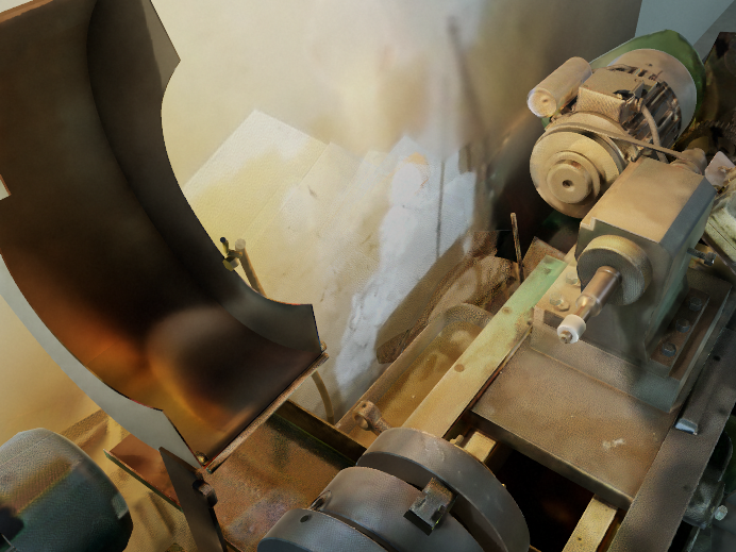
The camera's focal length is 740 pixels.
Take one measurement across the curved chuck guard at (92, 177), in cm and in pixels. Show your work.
Actual span: about 37.9 cm
Edge pixels: (4, 10), (236, 450)
Apparent span = sqrt((236 - 4)^2 + (450 - 10)^2) = 497 px
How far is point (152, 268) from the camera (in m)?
0.739
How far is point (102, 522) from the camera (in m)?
0.637
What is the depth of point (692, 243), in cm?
82.9
